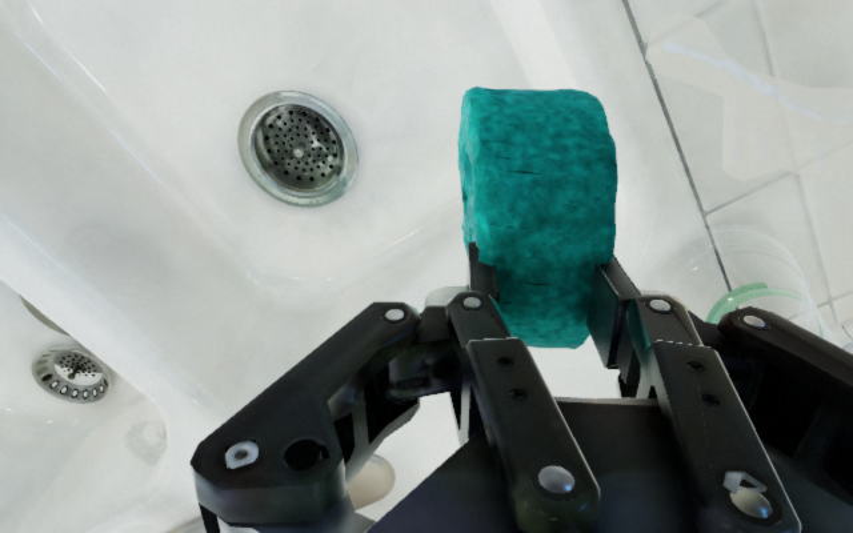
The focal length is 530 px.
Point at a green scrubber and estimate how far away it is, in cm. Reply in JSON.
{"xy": [561, 213], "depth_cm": 14.8}
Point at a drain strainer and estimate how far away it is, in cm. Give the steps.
Pixel: (289, 160)
Edge pixels: (264, 114), (332, 183)
Apparent size = √((332 - 264)² + (183 - 114)²) = 97 px
True size ≈ 8.9 cm
Depth = focal length · true size / apparent size = 530 · 8.9 / 97 = 48.6 cm
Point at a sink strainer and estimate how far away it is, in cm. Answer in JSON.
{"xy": [49, 356], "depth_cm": 61.8}
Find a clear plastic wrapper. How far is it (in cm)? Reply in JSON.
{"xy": [785, 131], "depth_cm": 29.1}
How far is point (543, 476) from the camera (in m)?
0.07
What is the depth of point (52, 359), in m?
0.62
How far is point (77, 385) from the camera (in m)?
0.65
